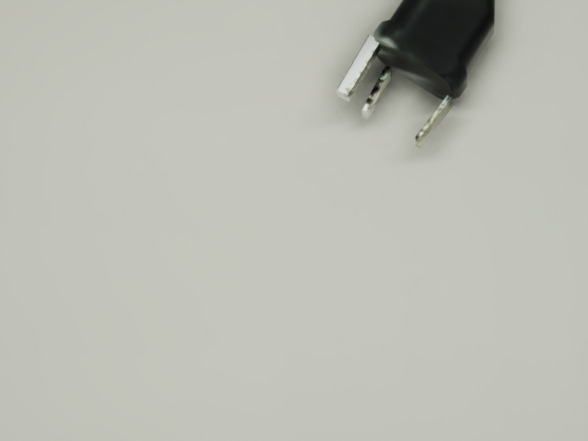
Checking: how far is the spot at pixel (236, 360) from the spot at pixel (547, 328) in inches? Round it.
Answer:
~4 in
So how far is the spot at pixel (343, 344) from the black power cord at (404, 46) in inches? Round it.
Answer:
~4 in
distance camera the spot at pixel (236, 360)
I need it in inches. Round it.
Answer:
~16 in
Not the pixel distance, the real one: how far is the spot at pixel (581, 396) from the spot at pixel (496, 227) in inches? Round it.
Answer:
~2 in
Range to the spot at pixel (343, 344) in inches? Round it.
Answer:
~16 in
How much distance separates the camera from the black power cord at (404, 46) in inches? Round it.
Answer:
~17 in
